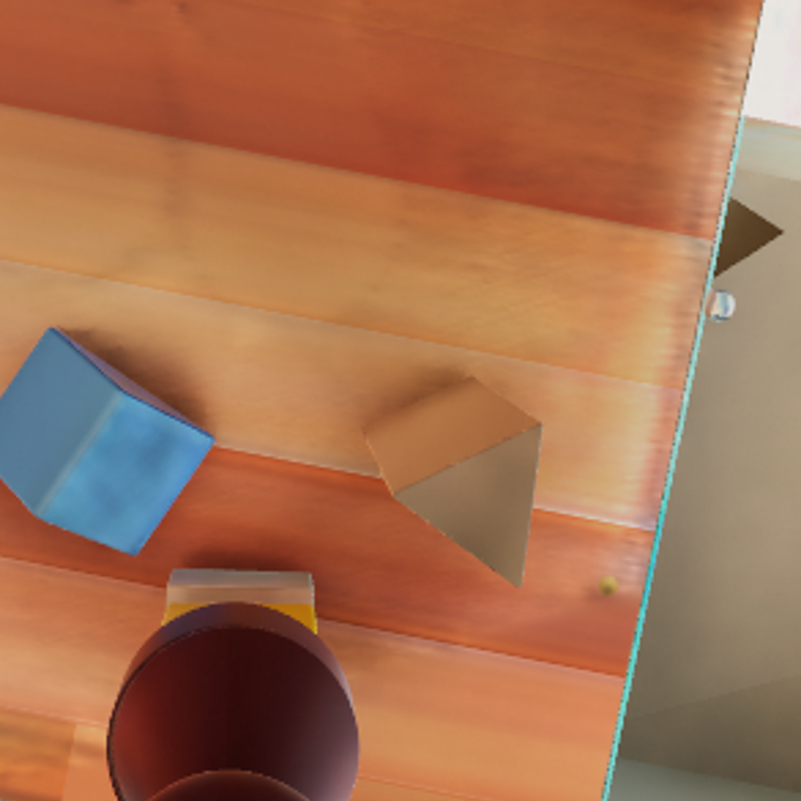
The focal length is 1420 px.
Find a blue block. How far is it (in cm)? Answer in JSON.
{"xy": [110, 449], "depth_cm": 27.1}
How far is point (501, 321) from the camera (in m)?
0.285
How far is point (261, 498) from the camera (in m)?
0.287
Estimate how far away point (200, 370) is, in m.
0.287
